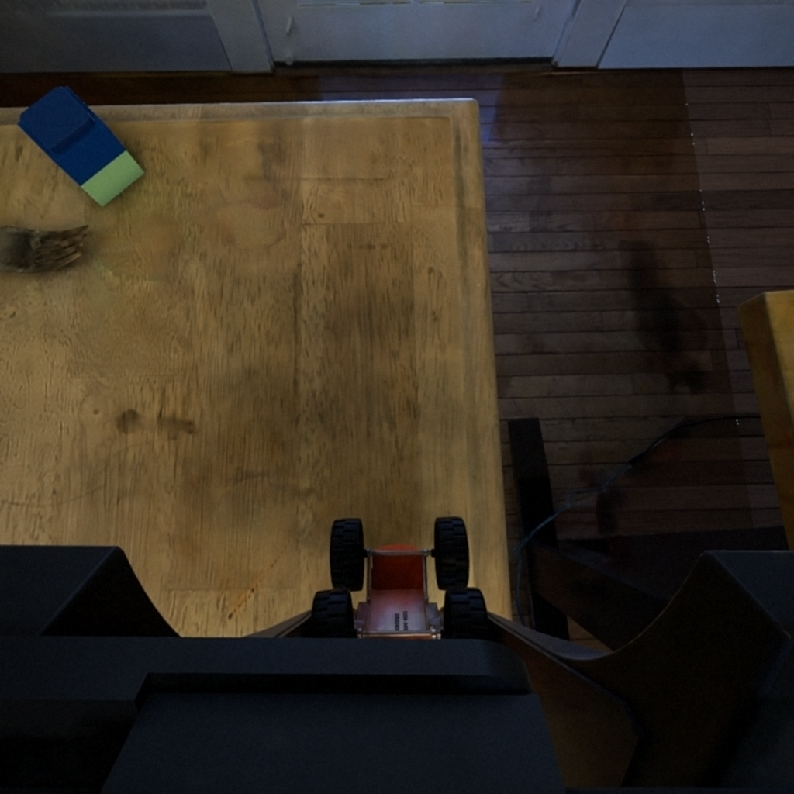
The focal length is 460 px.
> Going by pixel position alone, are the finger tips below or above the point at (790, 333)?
below
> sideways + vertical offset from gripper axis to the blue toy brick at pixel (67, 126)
left 6.5 inches and up 6.1 inches
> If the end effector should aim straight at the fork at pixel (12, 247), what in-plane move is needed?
left 8.6 inches and up 3.8 inches
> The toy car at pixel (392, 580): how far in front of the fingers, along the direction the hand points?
1.2 inches
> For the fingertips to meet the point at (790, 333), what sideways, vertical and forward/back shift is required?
right 10.4 inches, up 1.6 inches and forward 7.6 inches
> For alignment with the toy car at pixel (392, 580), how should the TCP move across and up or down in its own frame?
left 0.1 inches and down 0.6 inches
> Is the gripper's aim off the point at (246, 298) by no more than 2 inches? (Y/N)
N
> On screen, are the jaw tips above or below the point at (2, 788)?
above
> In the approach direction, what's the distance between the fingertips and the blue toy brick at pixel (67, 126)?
6.3 inches
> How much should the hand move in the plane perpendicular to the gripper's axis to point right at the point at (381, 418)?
left 0.3 inches and up 0.6 inches
